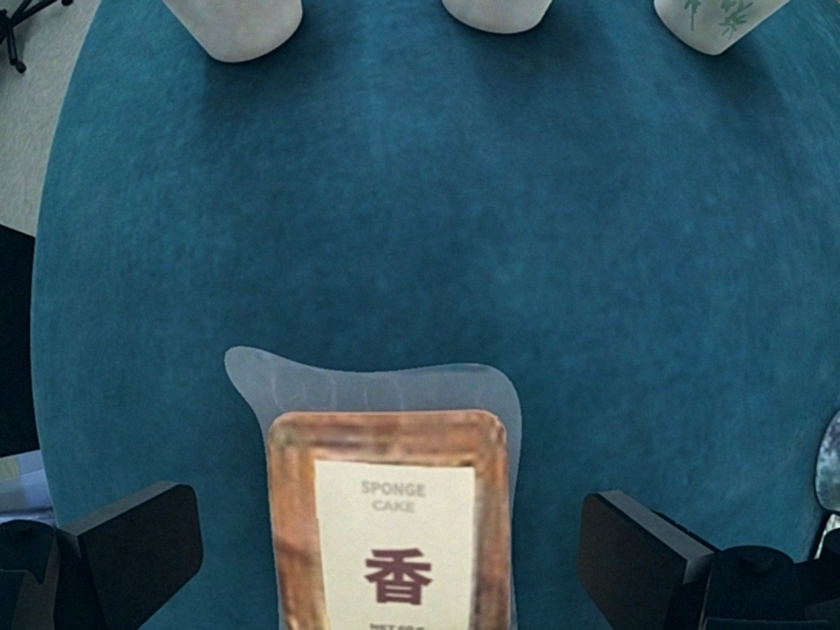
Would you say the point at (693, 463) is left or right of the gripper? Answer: Right
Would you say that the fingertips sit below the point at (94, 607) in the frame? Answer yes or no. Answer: No
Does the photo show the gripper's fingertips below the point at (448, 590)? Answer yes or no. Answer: No
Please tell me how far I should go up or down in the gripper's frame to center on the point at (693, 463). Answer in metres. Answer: Down 0.010 m
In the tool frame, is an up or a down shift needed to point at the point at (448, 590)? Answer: Down
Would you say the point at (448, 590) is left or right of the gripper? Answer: Right
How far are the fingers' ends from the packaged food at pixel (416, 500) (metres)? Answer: Around 0.026 m
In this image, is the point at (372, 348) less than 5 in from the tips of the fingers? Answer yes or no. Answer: Yes
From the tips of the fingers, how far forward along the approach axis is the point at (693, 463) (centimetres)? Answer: Around 6.3 cm
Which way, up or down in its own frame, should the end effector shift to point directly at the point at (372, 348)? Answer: Up
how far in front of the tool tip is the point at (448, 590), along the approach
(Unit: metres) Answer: Around 0.025 m
